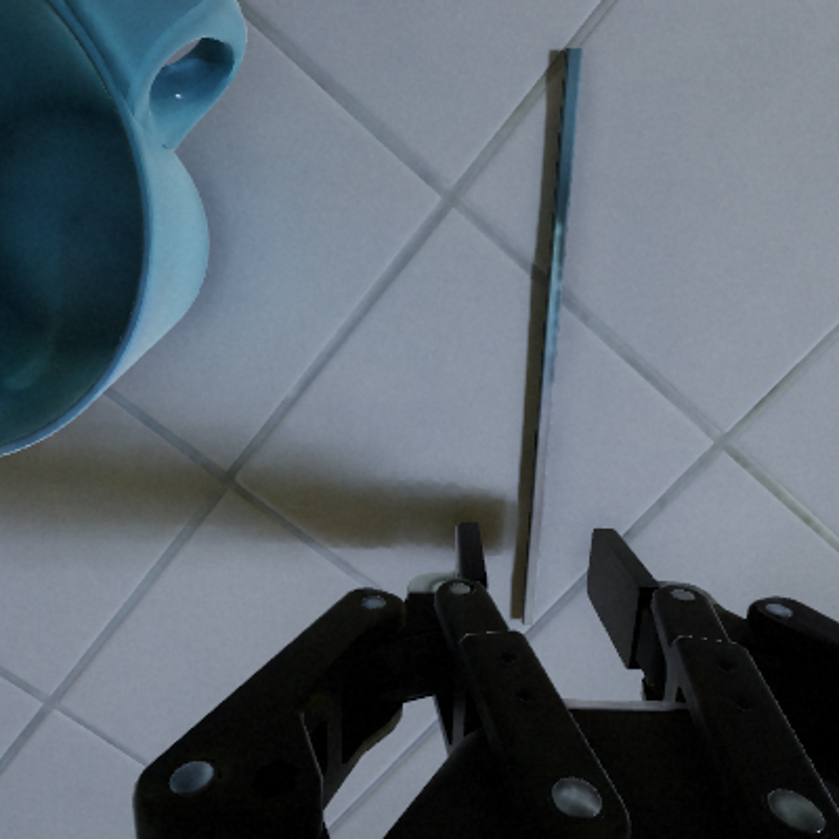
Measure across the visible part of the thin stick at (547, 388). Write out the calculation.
Actual size ≈ 17.1 cm
Edges: (529, 624), (574, 48)
Apparent size = √((574 - 529)² + (624 - 48)²) = 578 px
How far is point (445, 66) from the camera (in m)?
0.151
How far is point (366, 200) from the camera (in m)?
0.160
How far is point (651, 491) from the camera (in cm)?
18.0
